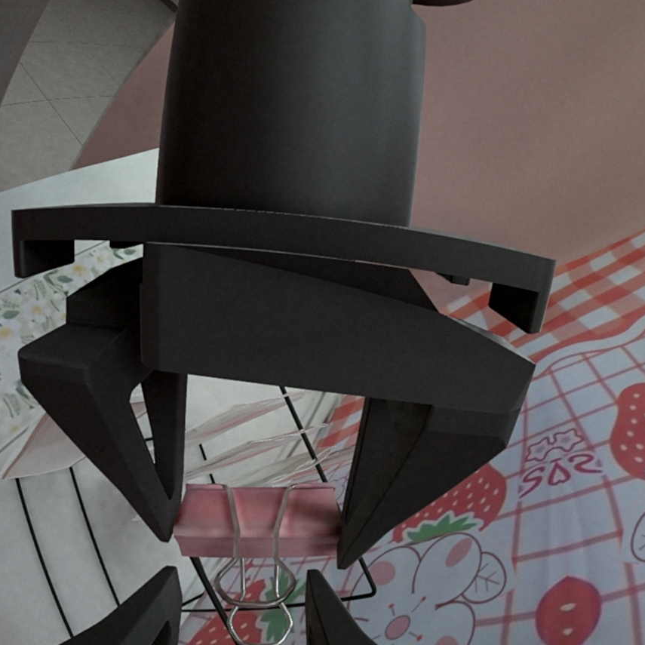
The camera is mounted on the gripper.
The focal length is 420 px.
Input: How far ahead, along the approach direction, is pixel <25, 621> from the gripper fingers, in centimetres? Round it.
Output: roughly 14 cm
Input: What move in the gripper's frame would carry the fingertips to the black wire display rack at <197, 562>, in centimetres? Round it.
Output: left by 3 cm, down by 7 cm and forward by 8 cm
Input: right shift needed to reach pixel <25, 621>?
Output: no
